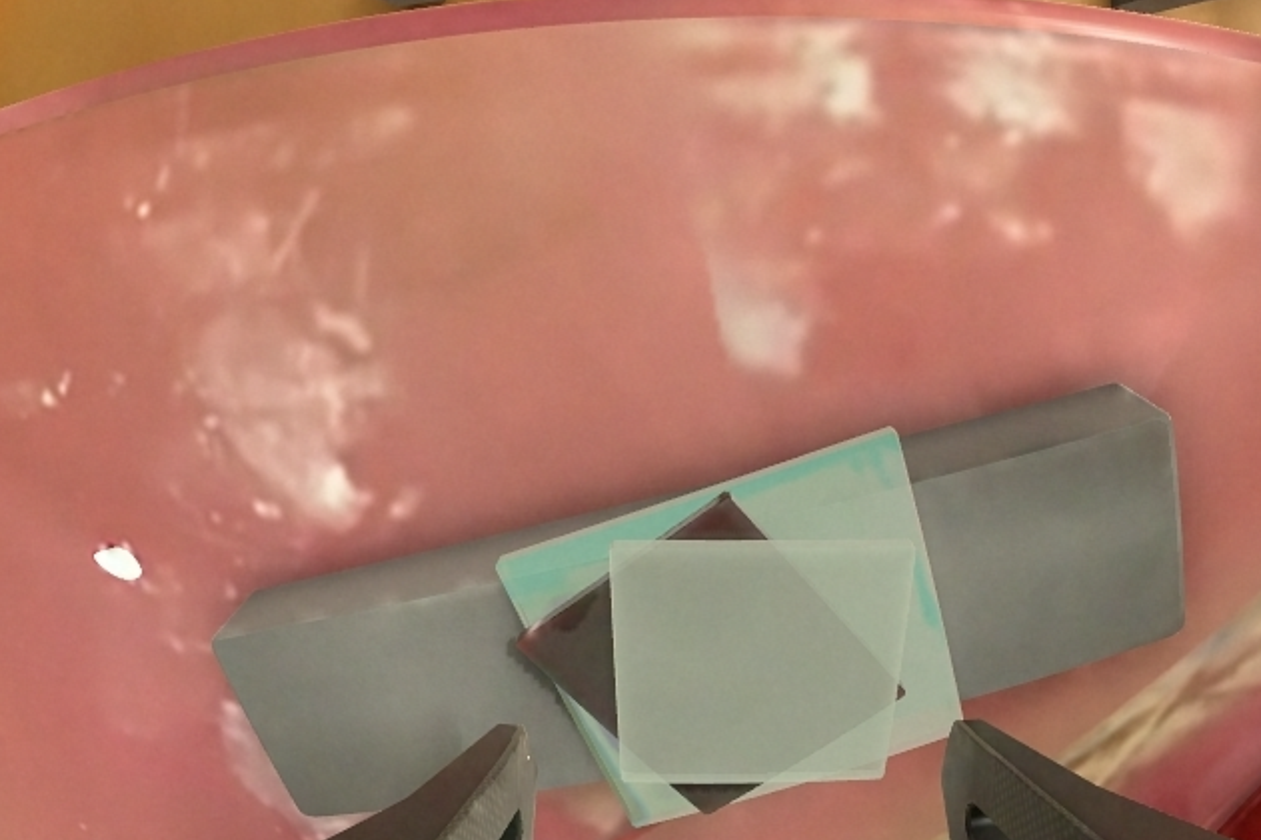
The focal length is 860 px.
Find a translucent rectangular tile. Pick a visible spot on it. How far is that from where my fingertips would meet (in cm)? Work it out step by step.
Where the fingertips would meet: at (742, 759), depth ≈ 13.1 cm
Translucent rectangular tile: at (756, 703), depth ≈ 15.3 cm
Forward = object depth - fingertip depth = 15.3 - 13.1 = 2.2 cm
Right of the fingertips ≈ 0.4 cm
Down from the fingertips ≈ -0.3 cm
Straight-line distance = sqrt(forward^2 + right^2 + down^2) = sqrt(2.2^2 + 0.4^2 + (-0.3)^2) = 2.3 cm
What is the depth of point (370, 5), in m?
0.63
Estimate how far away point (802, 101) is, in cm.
14.7
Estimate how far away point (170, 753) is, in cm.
20.2
